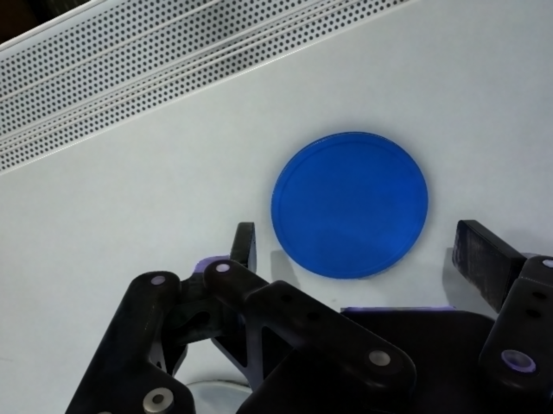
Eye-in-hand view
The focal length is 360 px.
Tell me if the spot at (x=314, y=254) is nearer to the camera than 10 centimetres. Answer yes or no.
No
Tell me if the spot at (x=389, y=190) is nearer to the camera than 14 centimetres. Answer yes or no.
No
Tell me if the spot at (x=301, y=14) is nearer to the camera than 70 centimetres. Answer yes or no.
Yes
